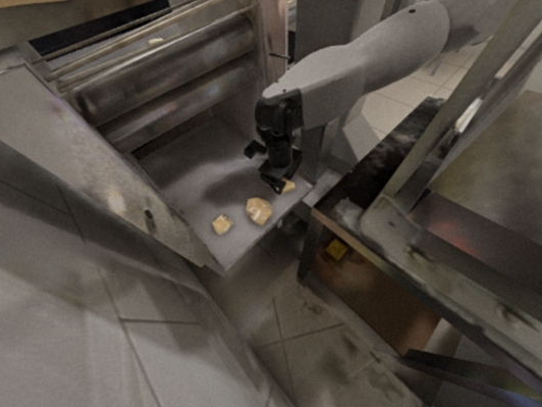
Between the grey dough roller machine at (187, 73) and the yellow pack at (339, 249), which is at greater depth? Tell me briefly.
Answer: I'd go with the yellow pack.
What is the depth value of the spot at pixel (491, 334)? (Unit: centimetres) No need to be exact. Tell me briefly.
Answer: Roughly 30 cm.
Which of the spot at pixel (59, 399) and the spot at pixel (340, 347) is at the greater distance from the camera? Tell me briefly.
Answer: The spot at pixel (340, 347).
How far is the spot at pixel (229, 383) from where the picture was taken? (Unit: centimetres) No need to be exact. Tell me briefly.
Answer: 47 cm, roughly.
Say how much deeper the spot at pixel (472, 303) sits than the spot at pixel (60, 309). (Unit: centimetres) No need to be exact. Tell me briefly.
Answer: 7 cm.
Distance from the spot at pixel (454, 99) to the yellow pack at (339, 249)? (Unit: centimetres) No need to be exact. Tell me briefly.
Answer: About 65 cm.
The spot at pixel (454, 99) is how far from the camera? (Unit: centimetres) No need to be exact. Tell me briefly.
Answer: 24 cm or so.
